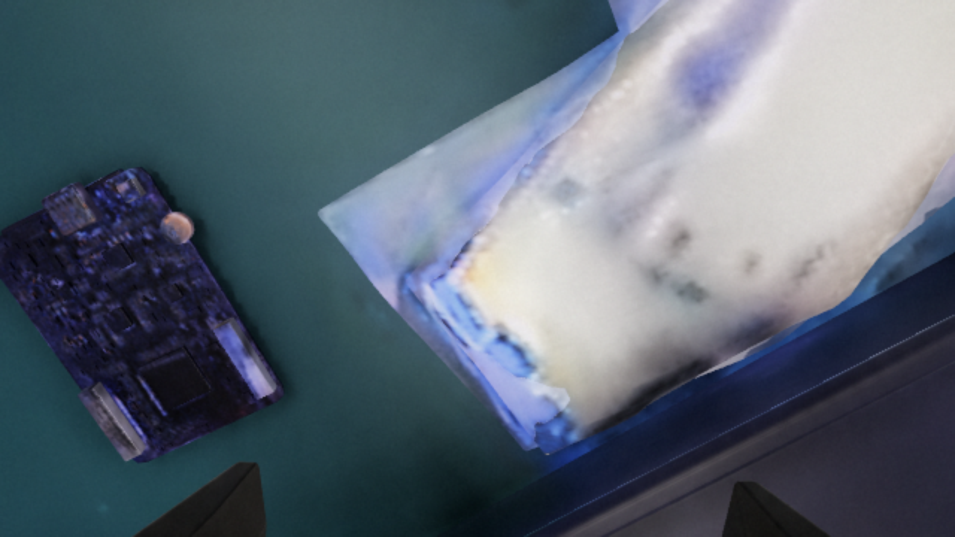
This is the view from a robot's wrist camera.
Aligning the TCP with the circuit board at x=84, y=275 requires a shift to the left.
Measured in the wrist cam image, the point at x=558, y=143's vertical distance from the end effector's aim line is 34 millimetres up.
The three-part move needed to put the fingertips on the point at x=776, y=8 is 53 millimetres right, 60 millimetres up and 68 millimetres forward.
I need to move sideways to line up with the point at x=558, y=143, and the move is 13 millimetres right.
